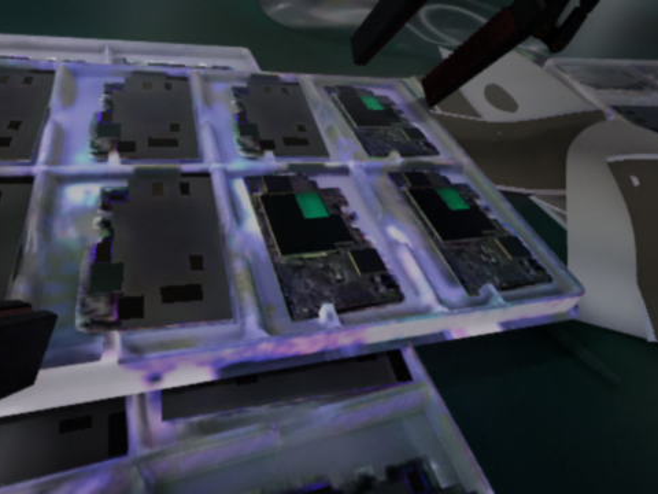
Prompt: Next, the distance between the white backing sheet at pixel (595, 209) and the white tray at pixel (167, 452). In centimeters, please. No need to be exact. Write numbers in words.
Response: Thirty-one centimetres

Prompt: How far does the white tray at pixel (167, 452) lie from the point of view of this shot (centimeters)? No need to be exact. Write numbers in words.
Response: Fourteen centimetres

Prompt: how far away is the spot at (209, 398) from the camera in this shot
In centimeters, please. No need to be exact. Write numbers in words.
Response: Sixteen centimetres

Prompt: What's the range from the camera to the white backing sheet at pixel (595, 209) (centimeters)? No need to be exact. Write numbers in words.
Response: Thirty-two centimetres

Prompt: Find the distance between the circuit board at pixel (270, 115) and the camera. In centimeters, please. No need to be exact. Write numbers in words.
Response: Twenty-eight centimetres

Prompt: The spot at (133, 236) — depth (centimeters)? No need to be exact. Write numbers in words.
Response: Nineteen centimetres

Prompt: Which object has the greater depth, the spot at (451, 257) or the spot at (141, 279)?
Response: The spot at (451, 257)

